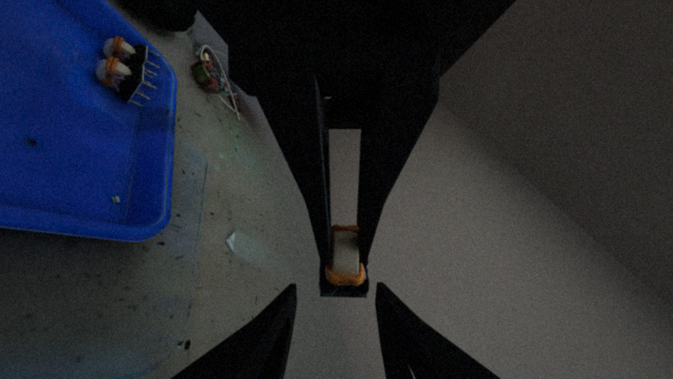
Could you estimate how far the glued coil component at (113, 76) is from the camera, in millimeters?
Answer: Around 196 mm
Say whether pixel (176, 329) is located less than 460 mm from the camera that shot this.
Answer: Yes
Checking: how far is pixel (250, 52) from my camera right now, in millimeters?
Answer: Around 64 mm
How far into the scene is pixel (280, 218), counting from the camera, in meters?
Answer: Around 0.506 m
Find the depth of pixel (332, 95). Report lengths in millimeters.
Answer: Around 82 mm
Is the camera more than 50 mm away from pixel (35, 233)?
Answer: Yes
